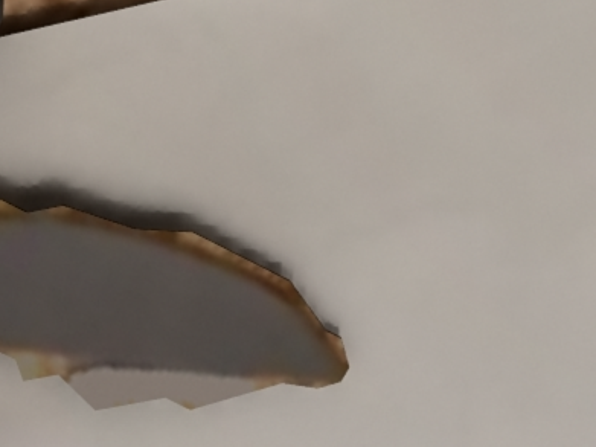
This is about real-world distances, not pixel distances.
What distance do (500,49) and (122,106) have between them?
0.240ft

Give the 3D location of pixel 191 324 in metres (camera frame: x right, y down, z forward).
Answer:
(-0.021, 0.020, 0.252)

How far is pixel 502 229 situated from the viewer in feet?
0.81

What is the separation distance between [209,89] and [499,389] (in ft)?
0.27

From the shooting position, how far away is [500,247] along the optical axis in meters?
0.25

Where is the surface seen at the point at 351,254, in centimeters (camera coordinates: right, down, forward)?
(1.0, 0.6, 24.9)

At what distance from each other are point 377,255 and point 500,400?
0.126 feet

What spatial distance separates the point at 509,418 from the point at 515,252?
3.4 cm

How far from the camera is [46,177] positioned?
9.85 inches

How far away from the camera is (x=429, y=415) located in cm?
25.4

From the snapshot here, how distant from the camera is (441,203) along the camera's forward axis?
246 millimetres

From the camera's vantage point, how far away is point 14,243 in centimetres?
25.0

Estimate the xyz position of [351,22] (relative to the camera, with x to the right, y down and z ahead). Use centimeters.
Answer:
(1.0, -3.8, 24.0)

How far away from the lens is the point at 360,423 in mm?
256

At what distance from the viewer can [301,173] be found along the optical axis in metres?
0.25

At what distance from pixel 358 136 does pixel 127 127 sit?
0.147 feet

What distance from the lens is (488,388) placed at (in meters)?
0.25
